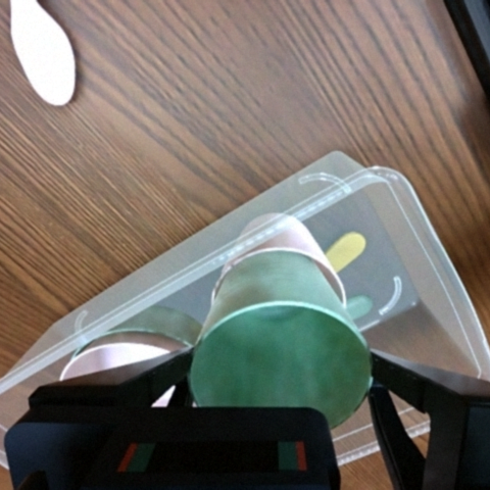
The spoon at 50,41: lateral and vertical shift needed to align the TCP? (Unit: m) 0.136 metres left and 0.156 metres up
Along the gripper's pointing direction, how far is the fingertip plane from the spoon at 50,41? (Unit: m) 0.091 metres
